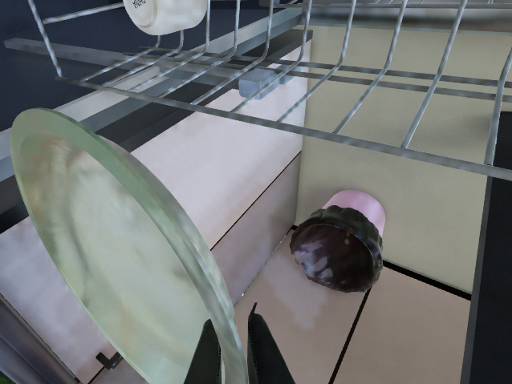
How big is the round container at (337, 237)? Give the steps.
Physical size ≈ 28.2 cm
Edges: (334, 290), (339, 191)
Size in the image = √((339 − 334)² + (290 − 191)²) = 99 px
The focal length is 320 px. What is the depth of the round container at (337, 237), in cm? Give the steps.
Distance from the camera = focal length × physical size / size in the image = 320 × 28.2 / 99 = 91.2 cm
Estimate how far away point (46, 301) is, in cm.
37.5
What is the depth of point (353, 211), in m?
0.809
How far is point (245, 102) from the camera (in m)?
0.232
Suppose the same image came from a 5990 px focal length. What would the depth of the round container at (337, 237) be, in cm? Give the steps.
Distance from the camera = focal length × physical size / size in the image = 5990 × 28.2 / 99 = 1706.2 cm
